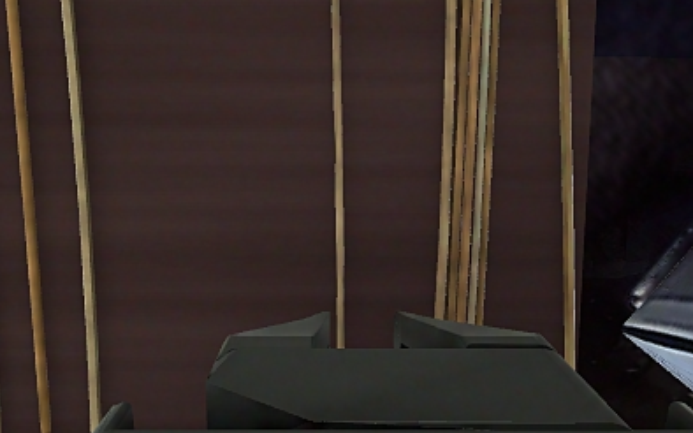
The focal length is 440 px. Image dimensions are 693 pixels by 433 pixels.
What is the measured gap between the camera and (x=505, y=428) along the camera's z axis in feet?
0.220

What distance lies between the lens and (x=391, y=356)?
0.280ft

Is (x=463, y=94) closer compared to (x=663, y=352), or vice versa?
(x=463, y=94)

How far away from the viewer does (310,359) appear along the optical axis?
0.084 m

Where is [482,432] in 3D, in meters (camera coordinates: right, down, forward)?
(0.020, 0.033, 0.067)

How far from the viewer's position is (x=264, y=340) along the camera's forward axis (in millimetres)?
89

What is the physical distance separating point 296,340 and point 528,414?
44 mm

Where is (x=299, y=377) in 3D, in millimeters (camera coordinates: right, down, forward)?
(-9, 30, 81)

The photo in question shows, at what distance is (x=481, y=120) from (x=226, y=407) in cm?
14.4

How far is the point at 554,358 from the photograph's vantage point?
85mm

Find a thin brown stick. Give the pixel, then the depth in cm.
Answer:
(486, 173), 17.9 cm

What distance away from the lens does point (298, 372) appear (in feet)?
0.268

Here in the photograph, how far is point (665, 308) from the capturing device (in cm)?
46.1

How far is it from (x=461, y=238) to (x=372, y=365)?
10.8 cm

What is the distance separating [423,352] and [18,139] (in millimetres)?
176

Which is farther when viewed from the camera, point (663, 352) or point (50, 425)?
point (663, 352)

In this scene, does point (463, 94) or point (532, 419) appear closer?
point (532, 419)

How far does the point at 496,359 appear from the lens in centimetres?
8.6
